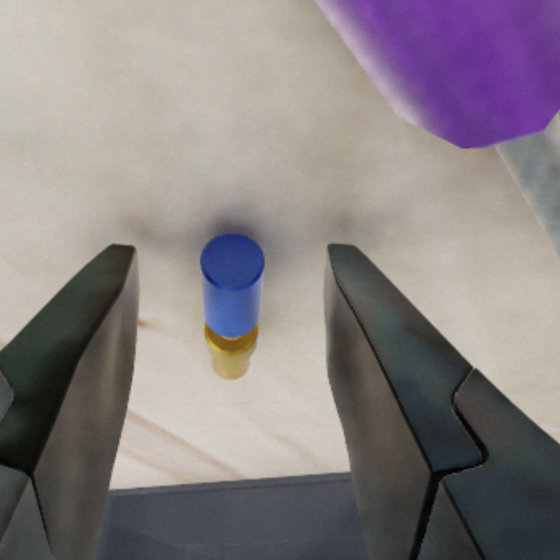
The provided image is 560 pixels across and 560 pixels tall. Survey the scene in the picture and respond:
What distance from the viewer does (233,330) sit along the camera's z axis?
0.138 metres

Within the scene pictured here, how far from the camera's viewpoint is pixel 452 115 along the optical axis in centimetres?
7.1

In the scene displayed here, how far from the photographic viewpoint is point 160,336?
16.9 cm

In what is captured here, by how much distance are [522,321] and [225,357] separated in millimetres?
58

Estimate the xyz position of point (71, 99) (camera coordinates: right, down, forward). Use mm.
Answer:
(-25, -21, 97)

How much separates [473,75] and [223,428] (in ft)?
0.586

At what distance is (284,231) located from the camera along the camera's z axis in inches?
5.08

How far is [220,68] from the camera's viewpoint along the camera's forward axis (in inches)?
3.64

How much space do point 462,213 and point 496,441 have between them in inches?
1.90

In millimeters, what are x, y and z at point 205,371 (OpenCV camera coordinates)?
(-17, 20, 189)

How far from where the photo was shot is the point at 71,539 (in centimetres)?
9.8

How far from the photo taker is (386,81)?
72 millimetres

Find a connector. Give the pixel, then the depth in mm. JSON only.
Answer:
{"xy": [238, 299], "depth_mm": 127}

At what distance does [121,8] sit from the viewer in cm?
8.3
